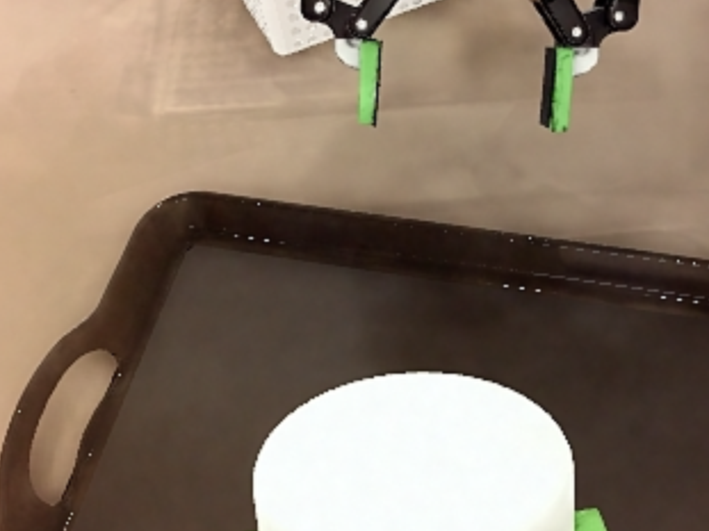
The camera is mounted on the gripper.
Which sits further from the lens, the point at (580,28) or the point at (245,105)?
the point at (245,105)
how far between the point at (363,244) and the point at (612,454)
17.7 cm
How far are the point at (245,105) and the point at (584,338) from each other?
27.8 cm
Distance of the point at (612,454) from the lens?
38.6 cm
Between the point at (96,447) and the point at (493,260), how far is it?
23.3 cm
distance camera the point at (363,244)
45.8 cm
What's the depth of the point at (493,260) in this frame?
44.3 cm
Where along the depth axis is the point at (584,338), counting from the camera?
42.2 cm
